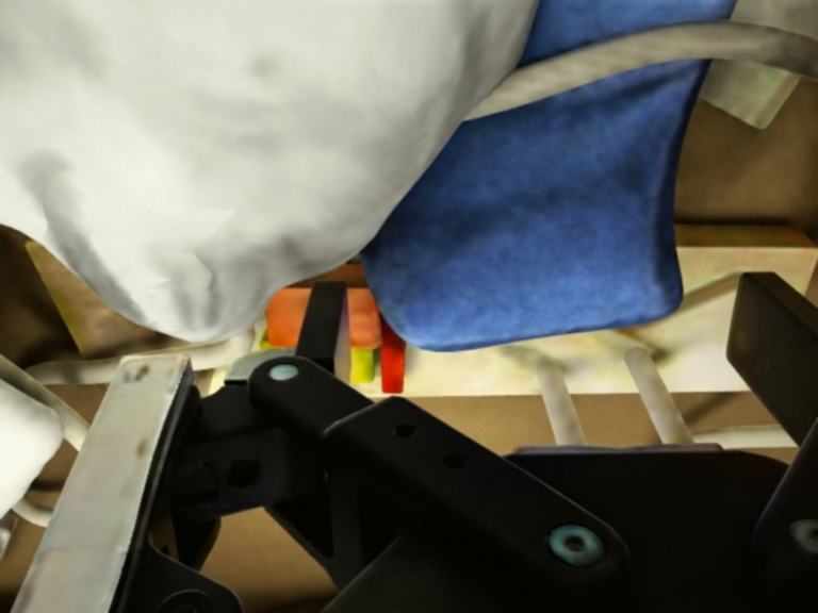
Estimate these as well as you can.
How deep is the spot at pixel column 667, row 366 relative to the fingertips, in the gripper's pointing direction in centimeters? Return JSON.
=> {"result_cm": 2.7}
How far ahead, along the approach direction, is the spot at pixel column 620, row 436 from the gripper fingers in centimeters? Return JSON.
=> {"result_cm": 4.6}
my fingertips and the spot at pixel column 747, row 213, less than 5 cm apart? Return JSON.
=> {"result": false}
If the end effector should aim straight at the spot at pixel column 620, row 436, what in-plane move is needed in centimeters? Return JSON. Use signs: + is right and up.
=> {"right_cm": 4.3, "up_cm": -7.6}
